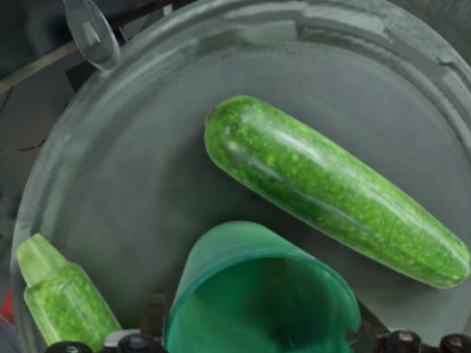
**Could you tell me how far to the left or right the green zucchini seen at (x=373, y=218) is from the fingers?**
Right: 6.1 centimetres.

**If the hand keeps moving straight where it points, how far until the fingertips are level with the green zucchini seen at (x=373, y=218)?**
Around 1.7 centimetres.

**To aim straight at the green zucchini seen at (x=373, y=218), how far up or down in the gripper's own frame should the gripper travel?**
Up: 3.6 centimetres.

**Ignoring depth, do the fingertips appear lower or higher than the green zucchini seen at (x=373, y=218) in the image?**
Lower.

